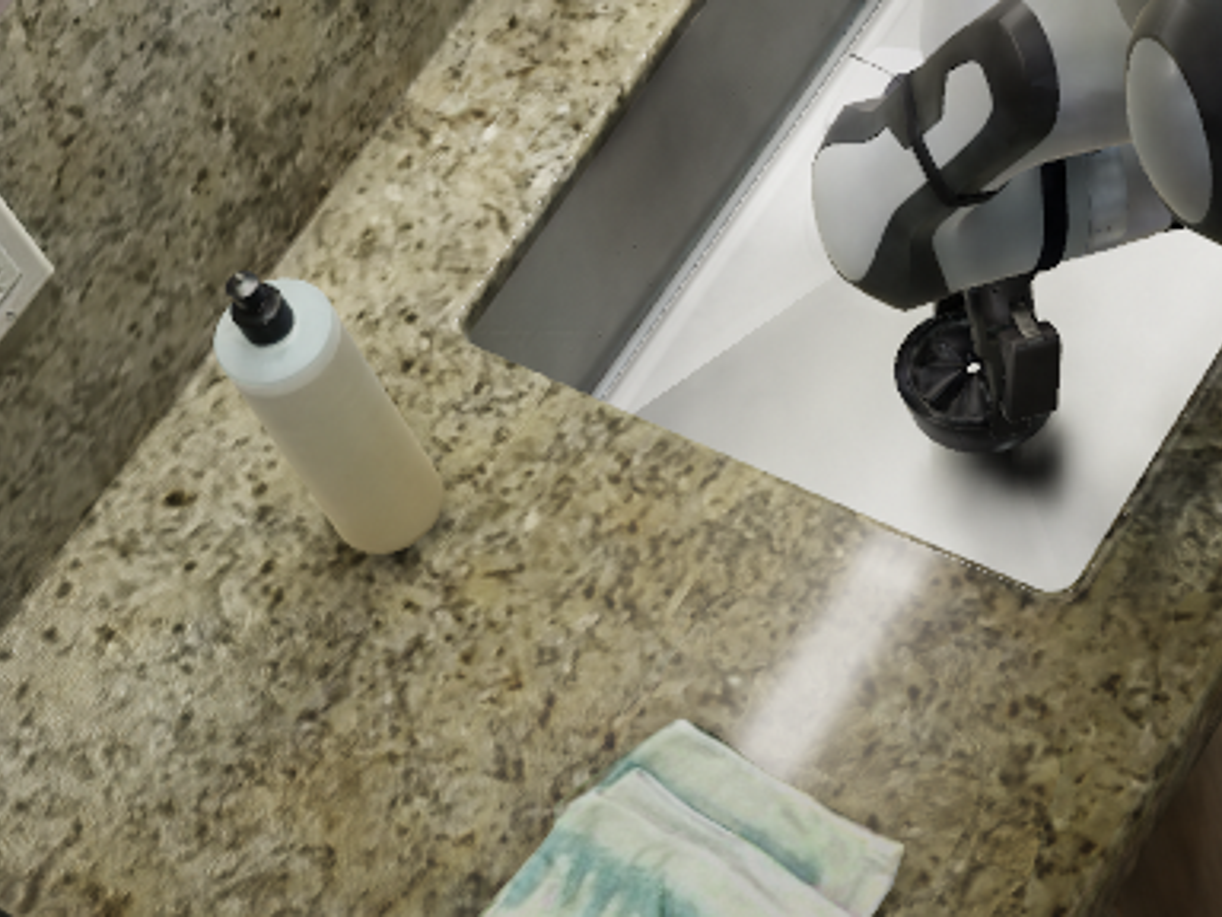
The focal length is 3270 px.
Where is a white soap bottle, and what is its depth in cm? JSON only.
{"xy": [303, 402], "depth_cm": 160.1}
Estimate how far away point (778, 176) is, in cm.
199.6
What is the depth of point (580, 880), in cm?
157.3
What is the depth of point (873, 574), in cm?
165.1
